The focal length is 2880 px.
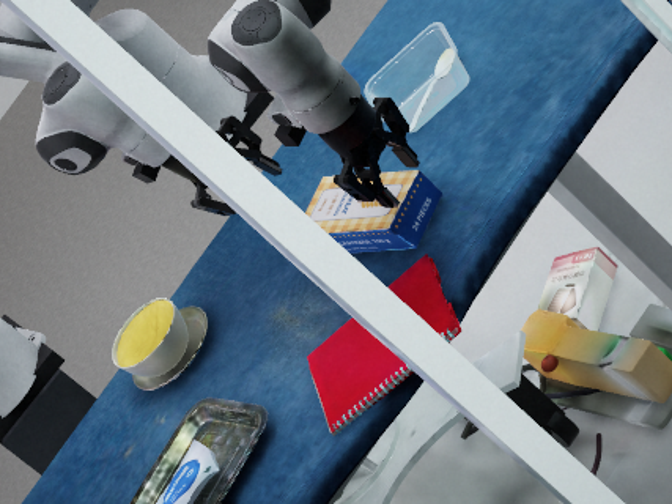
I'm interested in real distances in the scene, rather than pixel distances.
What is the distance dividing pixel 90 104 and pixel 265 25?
0.354m

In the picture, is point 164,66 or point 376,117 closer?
point 376,117

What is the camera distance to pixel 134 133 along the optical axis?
12.523 feet

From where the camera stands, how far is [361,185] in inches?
144.92

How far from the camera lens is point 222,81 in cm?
429.5

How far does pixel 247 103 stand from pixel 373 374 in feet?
2.490

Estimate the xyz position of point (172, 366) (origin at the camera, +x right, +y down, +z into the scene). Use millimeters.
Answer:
(-228, 159, 4014)

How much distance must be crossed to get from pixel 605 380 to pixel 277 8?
117.4cm

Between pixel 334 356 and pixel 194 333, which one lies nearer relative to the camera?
pixel 334 356

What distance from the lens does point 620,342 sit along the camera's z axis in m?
4.437

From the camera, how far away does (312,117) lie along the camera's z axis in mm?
3608

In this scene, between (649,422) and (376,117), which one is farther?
(649,422)

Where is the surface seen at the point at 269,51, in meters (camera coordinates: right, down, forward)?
(-0.081, -0.246, 3.532)

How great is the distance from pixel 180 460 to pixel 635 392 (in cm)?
89.2

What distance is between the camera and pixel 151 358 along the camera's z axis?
3.981m

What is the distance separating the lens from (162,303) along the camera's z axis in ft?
13.276

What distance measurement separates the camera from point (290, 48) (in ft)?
11.608
